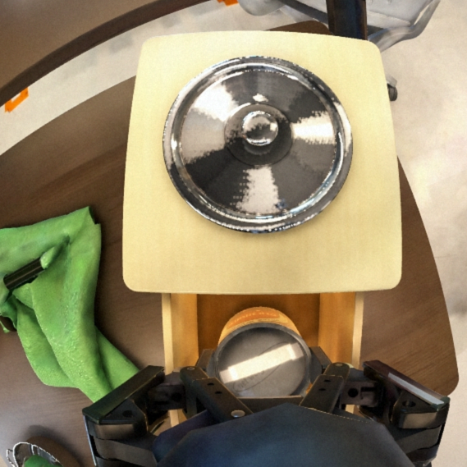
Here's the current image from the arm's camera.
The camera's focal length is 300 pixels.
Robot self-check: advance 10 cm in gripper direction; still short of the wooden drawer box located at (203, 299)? No
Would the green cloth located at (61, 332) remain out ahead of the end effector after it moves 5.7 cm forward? No
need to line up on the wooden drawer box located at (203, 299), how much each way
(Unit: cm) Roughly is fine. That's 5 cm to the left and 3 cm up.
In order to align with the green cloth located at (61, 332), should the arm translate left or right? Left, I think.
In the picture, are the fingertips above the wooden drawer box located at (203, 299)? No.
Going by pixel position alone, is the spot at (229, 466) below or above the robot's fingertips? The spot at (229, 466) appears below the robot's fingertips in the image.
